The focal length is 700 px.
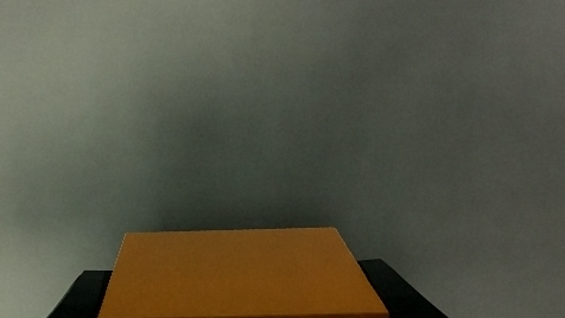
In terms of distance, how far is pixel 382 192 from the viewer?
0.530 ft

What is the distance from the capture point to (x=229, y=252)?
0.12 metres

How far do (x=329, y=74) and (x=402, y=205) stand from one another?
0.03 m

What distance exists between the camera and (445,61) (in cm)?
15.7

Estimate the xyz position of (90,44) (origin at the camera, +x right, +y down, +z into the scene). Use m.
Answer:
(-0.041, -0.024, 0.147)

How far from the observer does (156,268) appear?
0.11 metres

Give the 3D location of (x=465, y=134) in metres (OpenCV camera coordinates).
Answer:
(0.039, -0.005, 0.161)

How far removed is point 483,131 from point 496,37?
2.0cm

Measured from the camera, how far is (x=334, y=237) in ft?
0.42

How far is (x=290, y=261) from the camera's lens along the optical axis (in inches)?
4.57

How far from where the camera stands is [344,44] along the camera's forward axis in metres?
0.15

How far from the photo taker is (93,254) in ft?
0.51

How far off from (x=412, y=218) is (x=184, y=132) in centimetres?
5.5

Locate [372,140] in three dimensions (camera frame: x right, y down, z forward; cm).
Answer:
(1.9, -0.4, 15.9)

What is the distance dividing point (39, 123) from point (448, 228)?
95 millimetres

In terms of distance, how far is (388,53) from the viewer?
155 mm
